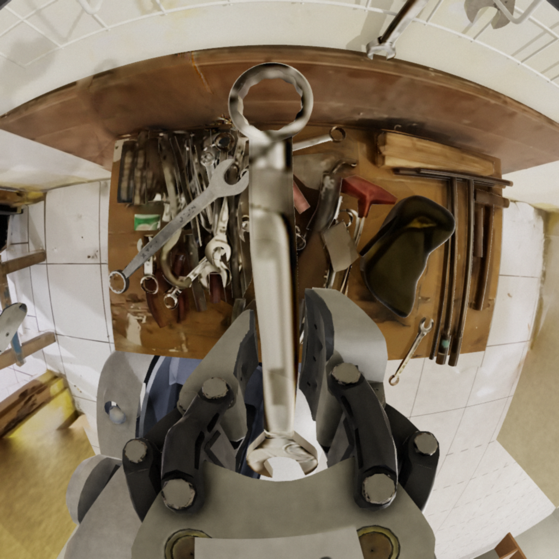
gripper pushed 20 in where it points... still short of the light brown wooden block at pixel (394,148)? no
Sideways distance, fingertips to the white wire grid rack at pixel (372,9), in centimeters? right 7.9 cm
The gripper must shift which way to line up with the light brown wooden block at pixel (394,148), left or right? right
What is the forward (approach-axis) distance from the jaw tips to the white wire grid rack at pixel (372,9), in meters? 0.149 m
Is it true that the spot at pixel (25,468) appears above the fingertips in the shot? no
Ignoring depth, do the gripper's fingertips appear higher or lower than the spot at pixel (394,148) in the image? lower
